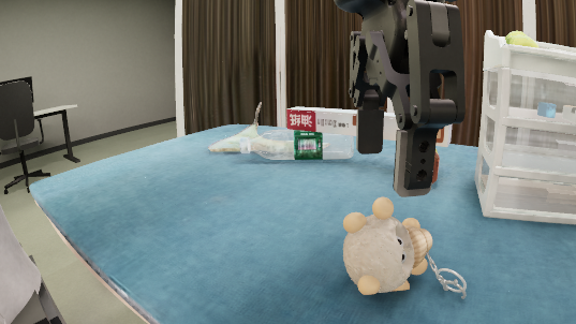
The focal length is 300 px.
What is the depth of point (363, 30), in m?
0.212
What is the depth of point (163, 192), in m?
0.438
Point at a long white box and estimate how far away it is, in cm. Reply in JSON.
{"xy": [303, 115], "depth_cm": 58.0}
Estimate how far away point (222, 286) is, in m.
0.237
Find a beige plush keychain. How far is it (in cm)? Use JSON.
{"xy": [390, 256], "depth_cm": 20.1}
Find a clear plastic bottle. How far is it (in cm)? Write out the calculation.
Pixel: (278, 148)
Endpoints: (247, 144), (353, 144)
Apparent span = 353 - 247 = 106 px
Physical span ~ 21.0 cm
Depth = focal length * physical span / apparent span = 300 * 21.0 / 106 = 59.4 cm
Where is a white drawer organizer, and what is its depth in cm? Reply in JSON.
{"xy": [552, 92], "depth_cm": 26.4}
